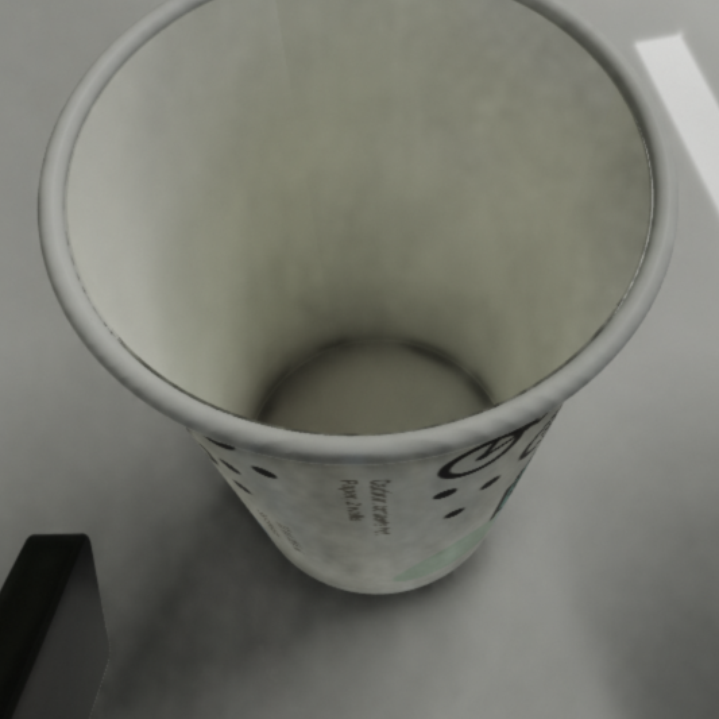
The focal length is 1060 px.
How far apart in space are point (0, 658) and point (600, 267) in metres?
0.105

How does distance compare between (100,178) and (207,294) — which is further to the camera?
(207,294)

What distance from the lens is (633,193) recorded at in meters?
0.154

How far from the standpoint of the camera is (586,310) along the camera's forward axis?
0.178m

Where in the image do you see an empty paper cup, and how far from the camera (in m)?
[329,234], 0.221 m

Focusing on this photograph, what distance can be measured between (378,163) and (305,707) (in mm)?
113

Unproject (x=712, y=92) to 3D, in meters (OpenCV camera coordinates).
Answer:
(0.104, -0.078, 0.301)

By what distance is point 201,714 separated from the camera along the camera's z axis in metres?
0.225

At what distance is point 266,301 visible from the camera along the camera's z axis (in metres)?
0.227

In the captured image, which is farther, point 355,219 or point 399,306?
point 399,306

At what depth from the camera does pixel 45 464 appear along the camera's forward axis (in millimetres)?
253

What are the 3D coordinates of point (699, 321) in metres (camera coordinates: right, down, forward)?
(0.087, -0.010, 0.264)

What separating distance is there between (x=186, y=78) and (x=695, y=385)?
0.148 m

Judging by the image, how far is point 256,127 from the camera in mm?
190

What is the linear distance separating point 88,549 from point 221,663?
0.343 ft

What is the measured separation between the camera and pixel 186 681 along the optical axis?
0.749 feet

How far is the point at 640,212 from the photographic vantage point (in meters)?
0.149

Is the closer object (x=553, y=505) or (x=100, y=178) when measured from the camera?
(x=100, y=178)
